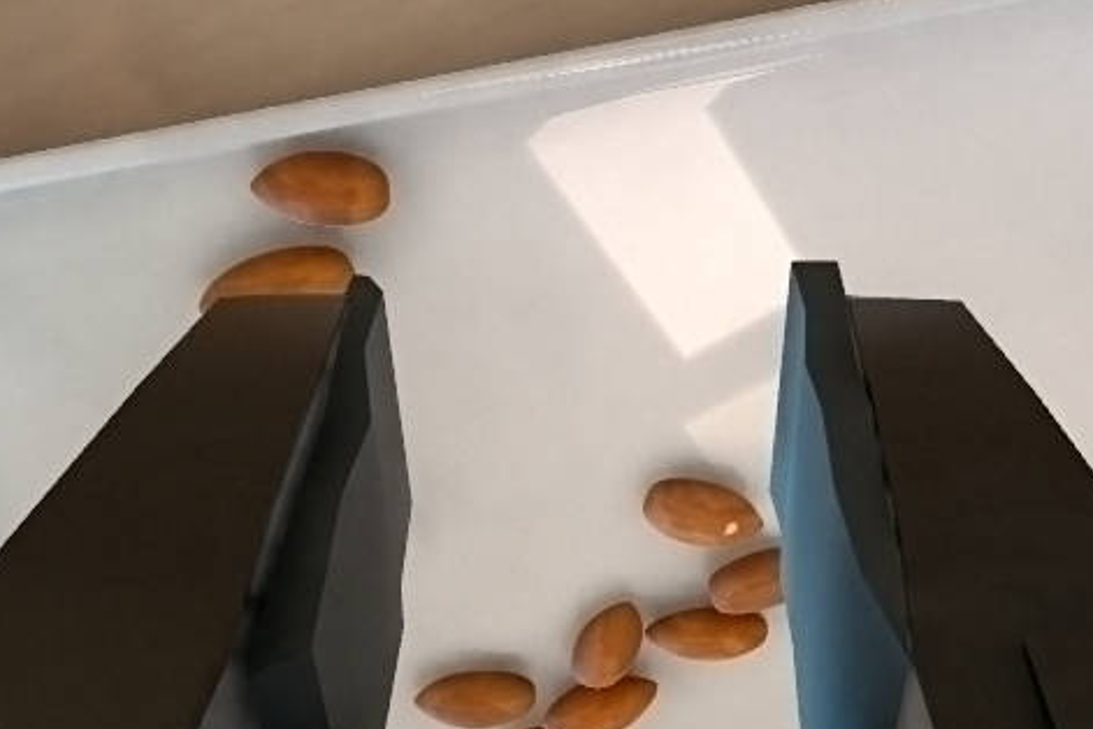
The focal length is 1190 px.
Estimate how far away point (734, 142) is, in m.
0.160
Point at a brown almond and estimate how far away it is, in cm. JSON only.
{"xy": [495, 702], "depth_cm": 21.0}
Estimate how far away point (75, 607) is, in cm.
6.1
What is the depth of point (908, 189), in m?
0.167
